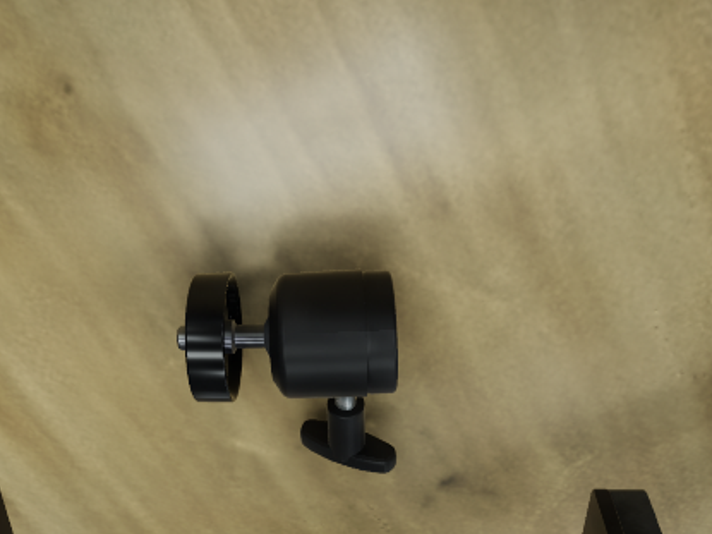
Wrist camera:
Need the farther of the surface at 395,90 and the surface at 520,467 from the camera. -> For the surface at 395,90 versus the surface at 520,467, the deeper object is the surface at 520,467.
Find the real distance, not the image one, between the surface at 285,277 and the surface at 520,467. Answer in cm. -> The 3D distance between the surface at 285,277 and the surface at 520,467 comes to 9.8 centimeters.
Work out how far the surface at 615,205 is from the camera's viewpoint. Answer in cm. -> In this image, the depth of the surface at 615,205 is roughly 19.9 centimeters.
